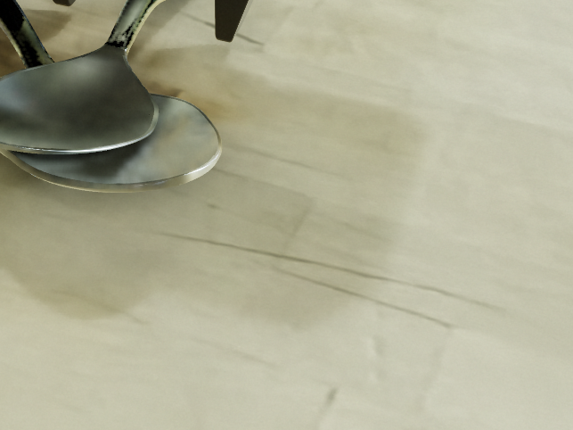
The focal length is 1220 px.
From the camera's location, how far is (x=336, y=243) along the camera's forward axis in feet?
0.80

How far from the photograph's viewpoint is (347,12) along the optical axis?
0.31m

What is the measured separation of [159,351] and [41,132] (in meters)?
0.06

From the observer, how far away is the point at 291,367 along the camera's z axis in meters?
0.22

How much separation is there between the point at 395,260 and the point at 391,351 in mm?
24

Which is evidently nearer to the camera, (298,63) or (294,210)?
(294,210)

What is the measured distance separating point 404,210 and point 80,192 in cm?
6.7

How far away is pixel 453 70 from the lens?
0.29 m

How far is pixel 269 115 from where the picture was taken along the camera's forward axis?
0.27 metres

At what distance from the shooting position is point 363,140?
0.27 metres

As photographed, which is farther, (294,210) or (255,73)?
(255,73)

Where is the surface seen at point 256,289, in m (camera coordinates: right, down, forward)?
(-0.006, 0.014, 0.231)

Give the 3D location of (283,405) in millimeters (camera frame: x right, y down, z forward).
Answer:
(-1, 32, 210)

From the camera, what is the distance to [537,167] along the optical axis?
267 millimetres

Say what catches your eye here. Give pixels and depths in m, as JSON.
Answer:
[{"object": "silver spoon", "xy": [79, 101], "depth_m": 0.262}]

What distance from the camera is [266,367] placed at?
21.6cm

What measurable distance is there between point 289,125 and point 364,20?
1.98 inches
